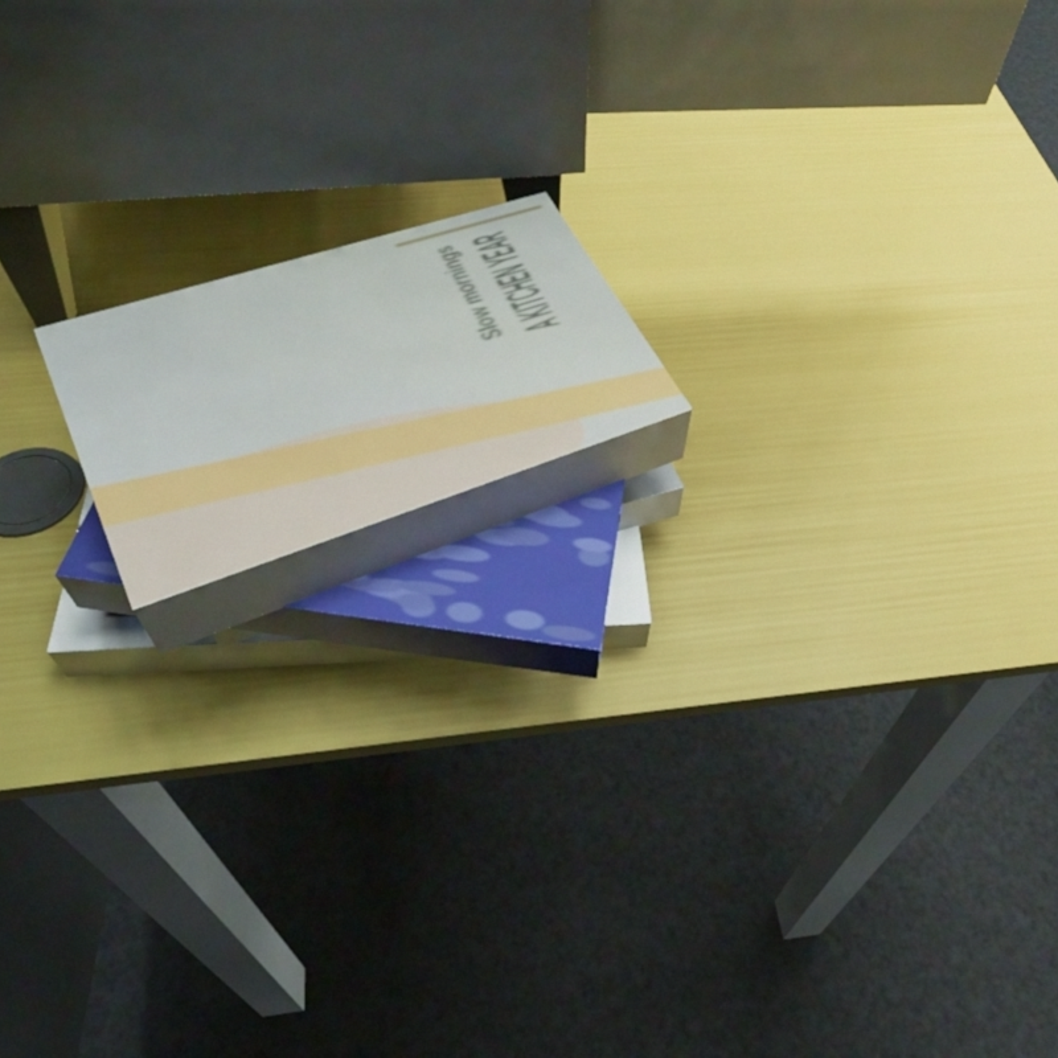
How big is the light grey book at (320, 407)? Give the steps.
Real size: about 22.5 cm
Edge pixels: (92, 493), (616, 297)
Size in pixels = sqrt((616 - 92)^2 + (493 - 297)^2) = 559 px
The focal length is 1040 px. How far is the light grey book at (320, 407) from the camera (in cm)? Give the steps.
Depth = focal length * real size / size in pixels = 1040 * 22.5 / 559 = 41.9 cm
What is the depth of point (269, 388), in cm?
41.7
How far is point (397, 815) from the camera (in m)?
1.157
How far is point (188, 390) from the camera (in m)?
0.413
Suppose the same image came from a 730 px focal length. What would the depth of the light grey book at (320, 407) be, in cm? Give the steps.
Depth = focal length * real size / size in pixels = 730 * 22.5 / 559 = 29.4 cm
